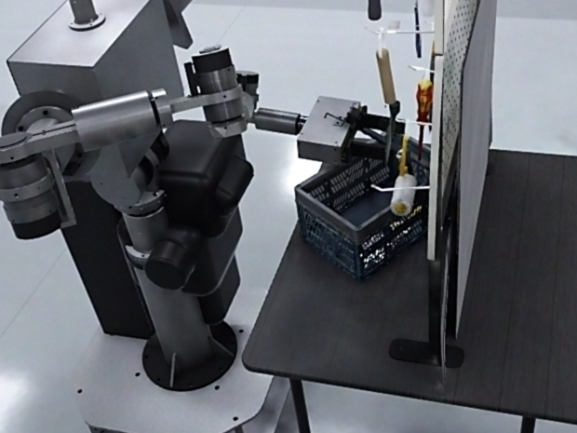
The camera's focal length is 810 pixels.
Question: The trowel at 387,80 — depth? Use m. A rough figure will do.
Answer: 1.2

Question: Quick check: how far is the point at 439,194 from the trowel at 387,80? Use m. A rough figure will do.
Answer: 0.2

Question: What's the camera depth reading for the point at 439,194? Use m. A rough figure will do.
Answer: 1.3

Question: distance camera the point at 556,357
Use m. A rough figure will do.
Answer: 1.5

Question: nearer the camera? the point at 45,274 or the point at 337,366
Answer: point at 337,366

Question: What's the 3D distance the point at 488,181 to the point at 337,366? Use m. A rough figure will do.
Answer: 0.6

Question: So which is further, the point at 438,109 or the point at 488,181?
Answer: point at 488,181

